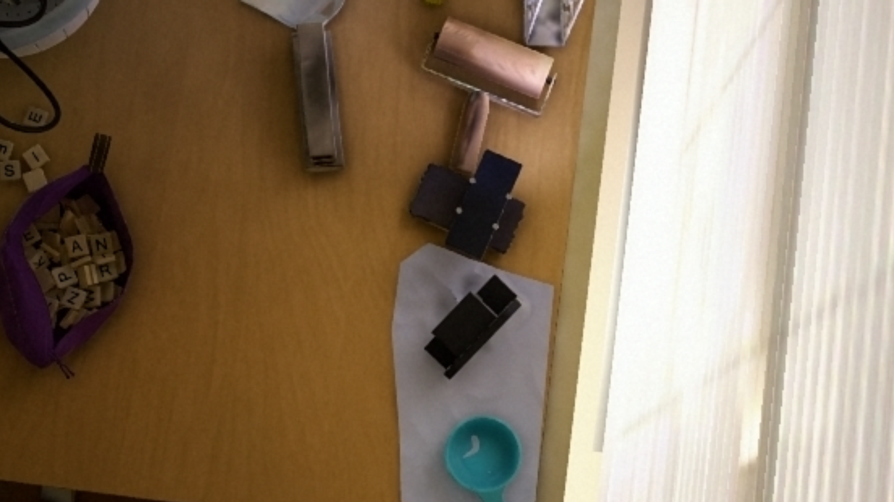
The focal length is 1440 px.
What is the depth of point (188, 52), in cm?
141.3
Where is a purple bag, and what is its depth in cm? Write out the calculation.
Pixel: (18, 277)
Endpoints: (14, 215), (127, 285)
Apparent size = √((127 − 14)² + (285 − 215)²) = 133 px
Real size ≈ 12.2 cm
Distance = focal length × real size ÷ apparent size = 1440 × 12.2 ÷ 133 = 132.1 cm
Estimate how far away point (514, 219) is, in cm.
139.7
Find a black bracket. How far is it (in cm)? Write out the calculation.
Pixel: (494, 308)
Endpoints: (435, 360), (508, 287)
Apparent size = √((508 − 435)² + (360 − 287)²) = 103 px
Real size ≈ 9.9 cm
Distance = focal length × real size ÷ apparent size = 1440 × 9.9 ÷ 103 = 138.4 cm
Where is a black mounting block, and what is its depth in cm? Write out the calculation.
Pixel: (502, 180)
Endpoints: (462, 252), (504, 157)
Apparent size = √((504 − 462)² + (252 − 157)²) = 104 px
Real size ≈ 10.0 cm
Distance = focal length × real size ÷ apparent size = 1440 × 10.0 ÷ 104 = 138.5 cm
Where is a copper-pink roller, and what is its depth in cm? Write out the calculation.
Pixel: (496, 65)
Endpoints: (450, 165), (501, 37)
Apparent size = √((501 − 450)² + (165 − 37)²) = 138 px
Real size ≈ 13.4 cm
Distance = focal length × real size ÷ apparent size = 1440 × 13.4 ÷ 138 = 139.8 cm
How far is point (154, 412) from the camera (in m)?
1.36
